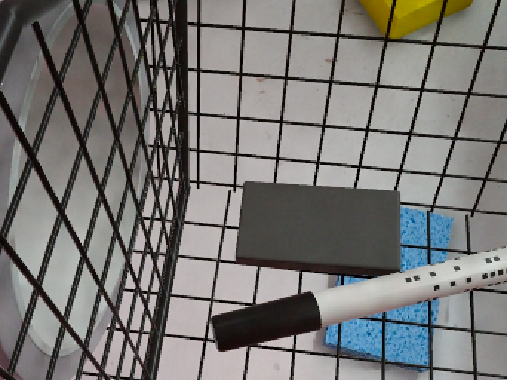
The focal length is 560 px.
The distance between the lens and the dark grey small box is 16.5 centimetres.
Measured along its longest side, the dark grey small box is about 4.7 centimetres.
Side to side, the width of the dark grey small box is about 2.7 centimetres.
